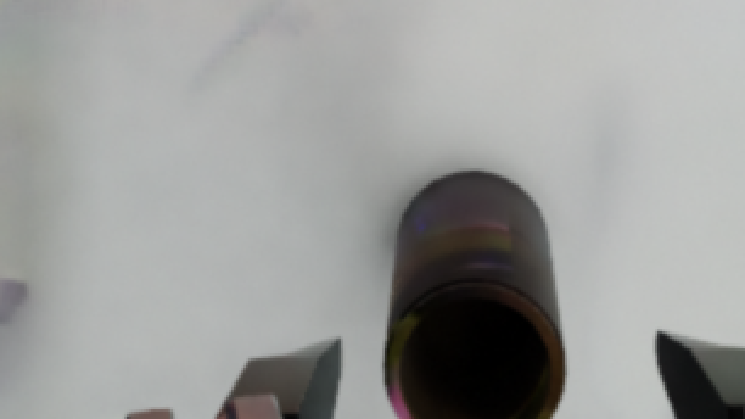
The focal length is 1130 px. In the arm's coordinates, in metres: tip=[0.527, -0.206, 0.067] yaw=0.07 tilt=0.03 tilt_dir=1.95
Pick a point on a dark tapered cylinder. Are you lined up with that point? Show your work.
Dark tapered cylinder: at (471, 266)
Spot straight below the gripper: (493, 288)
Error right in the image ~ -0.005 m
Error up in the image ~ 0.002 m
Image right, in the arm's axes = (cos(yaw), sin(yaw)) = (cos(0.07), sin(0.07)) = (0.998, 0.070)
Image up, in the arm's axes = (-sin(yaw), cos(yaw)) = (-0.070, 0.998)
Move = error right * image right + error up * image up = -0.005 * (0.998, 0.070) + 0.002 * (-0.070, 0.998) = (-0.005, 0.002) m
Target = tip + move = (0.527, -0.206) + (-0.005, 0.002) = (0.522, -0.204) m
Length of the move = sqrt((-0.005)**2 + 0.002**2) = 0.005 m
Lined up (within 0.02 m)? 0.005 < 0.02, so yes
